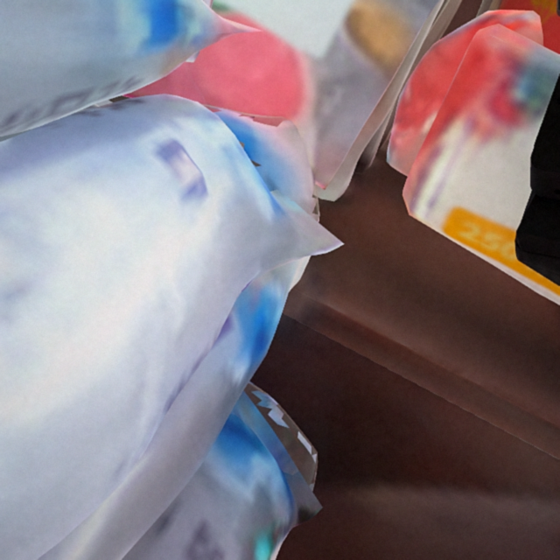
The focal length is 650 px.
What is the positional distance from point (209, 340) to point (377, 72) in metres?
0.17

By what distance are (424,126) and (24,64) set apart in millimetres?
202

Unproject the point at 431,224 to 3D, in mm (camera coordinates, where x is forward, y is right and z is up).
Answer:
(269, 63, 23)

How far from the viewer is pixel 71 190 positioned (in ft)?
0.46

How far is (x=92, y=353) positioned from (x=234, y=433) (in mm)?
168

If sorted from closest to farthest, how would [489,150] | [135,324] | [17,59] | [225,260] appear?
[135,324]
[17,59]
[225,260]
[489,150]

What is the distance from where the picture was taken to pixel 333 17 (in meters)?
0.29

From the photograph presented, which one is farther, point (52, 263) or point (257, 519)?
point (257, 519)

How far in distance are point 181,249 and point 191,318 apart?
0.057 feet

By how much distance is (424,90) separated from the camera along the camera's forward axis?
326 mm

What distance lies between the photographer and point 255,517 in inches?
10.09

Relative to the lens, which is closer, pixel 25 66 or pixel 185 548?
pixel 25 66

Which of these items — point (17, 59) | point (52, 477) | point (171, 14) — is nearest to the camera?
point (52, 477)

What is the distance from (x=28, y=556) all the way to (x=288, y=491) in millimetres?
182

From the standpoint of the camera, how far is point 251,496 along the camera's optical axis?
0.854ft

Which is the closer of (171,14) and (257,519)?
(171,14)

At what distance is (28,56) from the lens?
0.17 meters

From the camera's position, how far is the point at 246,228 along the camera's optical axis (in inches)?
8.52

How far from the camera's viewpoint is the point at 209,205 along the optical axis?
184 mm

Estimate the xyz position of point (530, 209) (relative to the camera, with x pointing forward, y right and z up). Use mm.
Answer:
(215, 84, 23)

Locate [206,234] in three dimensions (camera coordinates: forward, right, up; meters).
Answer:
(0.176, -0.020, 0.013)

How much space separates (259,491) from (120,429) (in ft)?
0.50

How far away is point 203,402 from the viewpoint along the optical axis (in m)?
0.23
